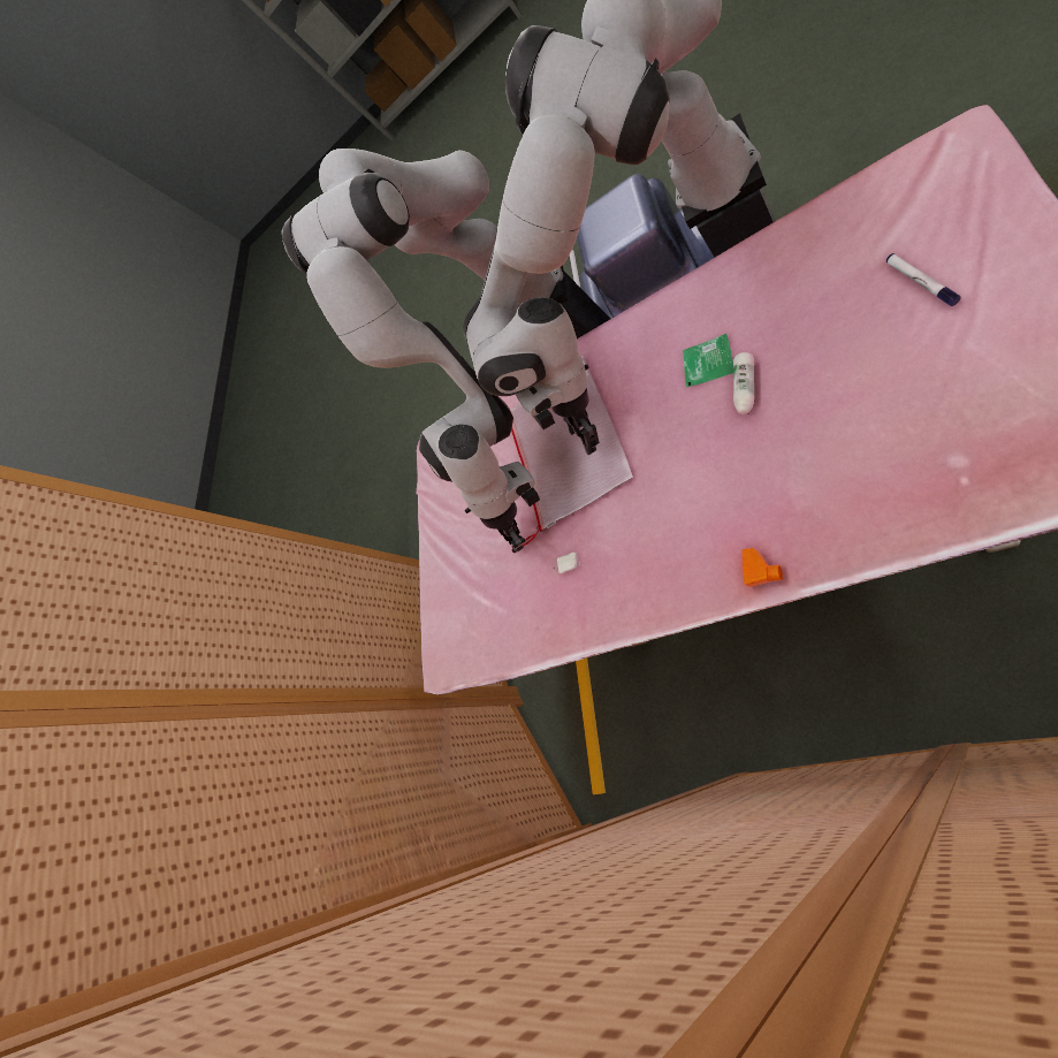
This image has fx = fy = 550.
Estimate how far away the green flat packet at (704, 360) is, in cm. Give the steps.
True size ≈ 9.5 cm
Endpoints: (683, 368), (730, 352)
Size in pixels = √((730 − 683)² + (368 − 352)²) = 50 px
Depth = focal length × true size / size in pixels = 550 × 9.5 / 50 = 104.5 cm
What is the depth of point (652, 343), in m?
1.178
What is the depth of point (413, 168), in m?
1.024
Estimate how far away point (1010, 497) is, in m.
0.751
